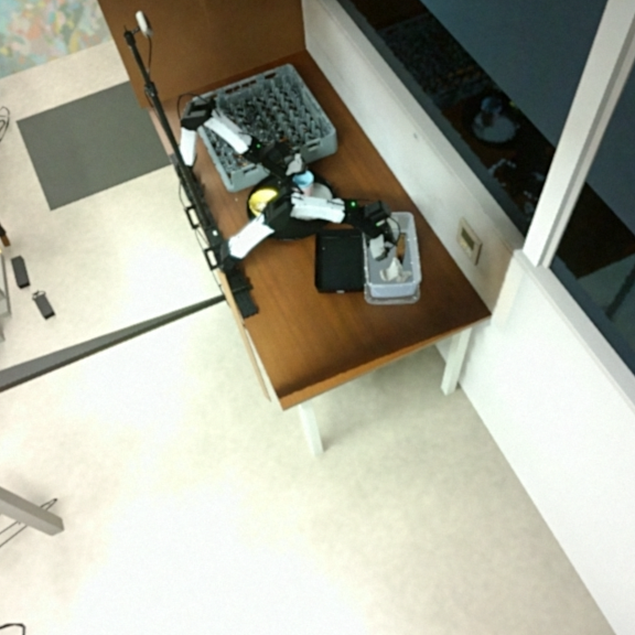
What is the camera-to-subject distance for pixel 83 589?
2578 millimetres

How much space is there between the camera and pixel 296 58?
2968 mm

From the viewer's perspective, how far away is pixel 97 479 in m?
2.802

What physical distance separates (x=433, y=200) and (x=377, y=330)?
20.56 inches

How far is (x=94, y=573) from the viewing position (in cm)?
260.4

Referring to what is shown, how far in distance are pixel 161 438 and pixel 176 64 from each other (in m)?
1.669

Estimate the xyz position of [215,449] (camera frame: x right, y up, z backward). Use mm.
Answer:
(-455, -588, -2827)

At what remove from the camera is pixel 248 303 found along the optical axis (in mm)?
2295

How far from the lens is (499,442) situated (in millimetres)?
2700

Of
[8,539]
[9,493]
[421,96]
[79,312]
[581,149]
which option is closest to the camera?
[581,149]

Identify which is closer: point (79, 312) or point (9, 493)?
point (9, 493)

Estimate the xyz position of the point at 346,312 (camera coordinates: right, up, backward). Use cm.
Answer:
(10.5, 1.8, -226.7)

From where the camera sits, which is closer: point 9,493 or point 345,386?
point 9,493

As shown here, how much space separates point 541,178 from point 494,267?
1.389 feet

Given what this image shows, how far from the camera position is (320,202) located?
2067mm

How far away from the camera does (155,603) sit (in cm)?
252.9

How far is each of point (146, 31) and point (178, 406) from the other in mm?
1732

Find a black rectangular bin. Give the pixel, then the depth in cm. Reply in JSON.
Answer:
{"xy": [340, 275], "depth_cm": 234.5}

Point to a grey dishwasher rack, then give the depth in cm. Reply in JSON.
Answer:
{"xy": [324, 147], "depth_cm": 260.5}
